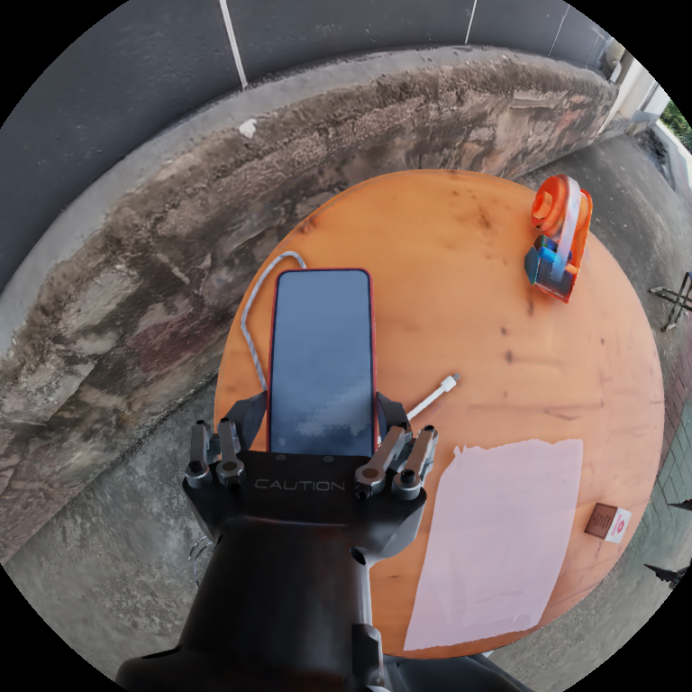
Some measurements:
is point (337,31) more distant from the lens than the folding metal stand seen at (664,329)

no

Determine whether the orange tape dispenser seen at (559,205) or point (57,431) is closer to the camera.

orange tape dispenser seen at (559,205)

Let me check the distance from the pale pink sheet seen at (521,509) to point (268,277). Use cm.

37.4

